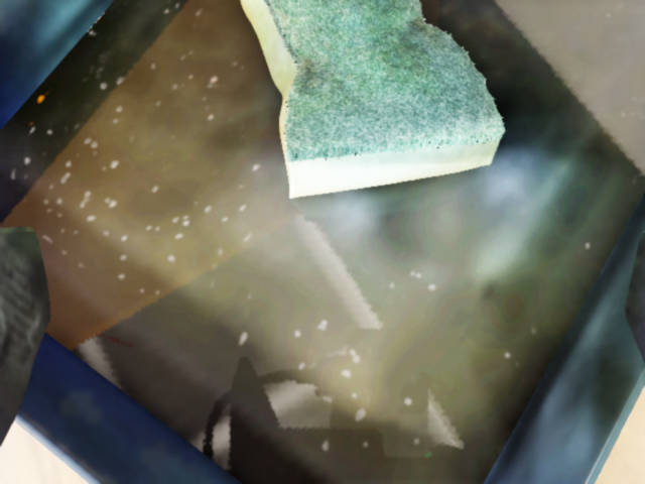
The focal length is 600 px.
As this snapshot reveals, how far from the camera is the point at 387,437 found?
0.147m

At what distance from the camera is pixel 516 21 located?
0.586 feet

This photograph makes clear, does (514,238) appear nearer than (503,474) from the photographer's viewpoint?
No

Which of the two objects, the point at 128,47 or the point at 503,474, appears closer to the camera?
the point at 503,474

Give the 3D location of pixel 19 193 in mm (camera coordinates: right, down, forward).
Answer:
(-88, -14, 173)

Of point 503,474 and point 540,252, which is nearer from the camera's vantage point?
point 503,474

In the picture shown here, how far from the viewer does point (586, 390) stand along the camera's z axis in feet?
0.409

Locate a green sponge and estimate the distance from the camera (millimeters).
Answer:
(389,122), 143 millimeters

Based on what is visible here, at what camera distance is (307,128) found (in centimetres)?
14.6

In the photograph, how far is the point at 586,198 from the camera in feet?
0.529

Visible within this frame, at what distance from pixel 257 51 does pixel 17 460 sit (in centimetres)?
13.2

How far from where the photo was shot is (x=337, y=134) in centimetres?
14.3

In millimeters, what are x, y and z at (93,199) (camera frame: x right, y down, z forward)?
(-65, -12, 171)

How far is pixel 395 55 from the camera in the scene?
0.506 ft

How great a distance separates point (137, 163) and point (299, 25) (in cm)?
6.1

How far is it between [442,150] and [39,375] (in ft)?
0.357

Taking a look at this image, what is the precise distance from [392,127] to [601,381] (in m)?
0.072

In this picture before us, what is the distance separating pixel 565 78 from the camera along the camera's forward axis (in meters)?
0.172
